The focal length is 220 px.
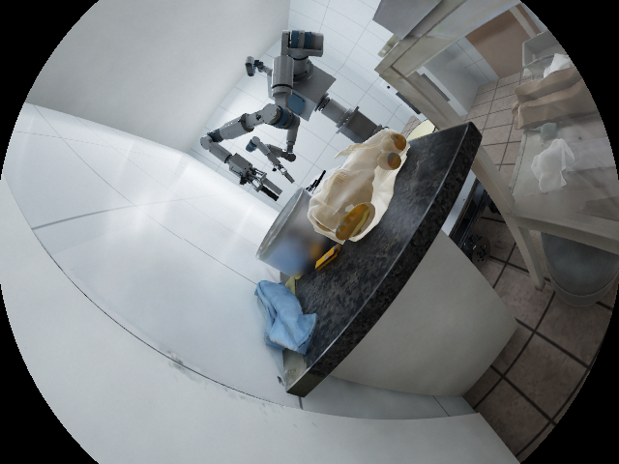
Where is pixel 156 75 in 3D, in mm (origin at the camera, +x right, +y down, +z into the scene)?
(-1351, -1376, 1204)

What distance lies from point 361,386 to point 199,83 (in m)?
2.959

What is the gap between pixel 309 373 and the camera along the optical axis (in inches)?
11.80

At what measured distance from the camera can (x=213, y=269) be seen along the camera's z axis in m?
0.555

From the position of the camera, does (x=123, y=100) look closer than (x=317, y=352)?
No

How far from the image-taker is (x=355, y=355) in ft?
1.393

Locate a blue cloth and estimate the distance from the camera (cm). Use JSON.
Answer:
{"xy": [280, 304], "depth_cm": 47.2}

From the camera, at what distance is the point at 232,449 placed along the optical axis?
6.04 inches

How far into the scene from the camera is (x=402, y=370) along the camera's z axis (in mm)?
465

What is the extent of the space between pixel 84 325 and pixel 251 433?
0.272m

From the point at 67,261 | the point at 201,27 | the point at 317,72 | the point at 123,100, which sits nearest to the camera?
the point at 67,261

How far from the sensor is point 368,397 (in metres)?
0.404

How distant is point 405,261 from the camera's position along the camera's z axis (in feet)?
0.924

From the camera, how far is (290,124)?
2.160 feet

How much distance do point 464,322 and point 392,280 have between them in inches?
16.60

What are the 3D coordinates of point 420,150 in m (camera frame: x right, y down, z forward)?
(0.224, -0.166, 0.377)

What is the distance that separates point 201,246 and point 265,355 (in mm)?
411

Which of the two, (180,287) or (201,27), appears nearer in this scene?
(180,287)
